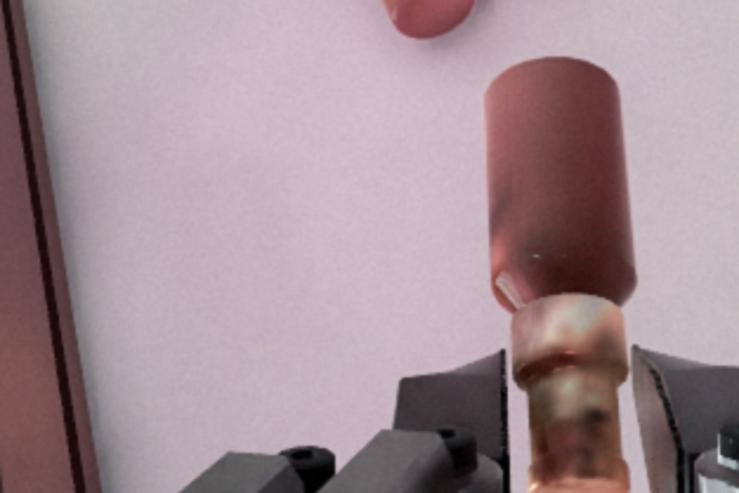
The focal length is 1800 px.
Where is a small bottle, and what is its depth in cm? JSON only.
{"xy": [579, 463], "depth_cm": 21.2}
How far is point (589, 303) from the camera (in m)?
0.223
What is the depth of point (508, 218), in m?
0.230
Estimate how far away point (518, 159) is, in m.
0.233
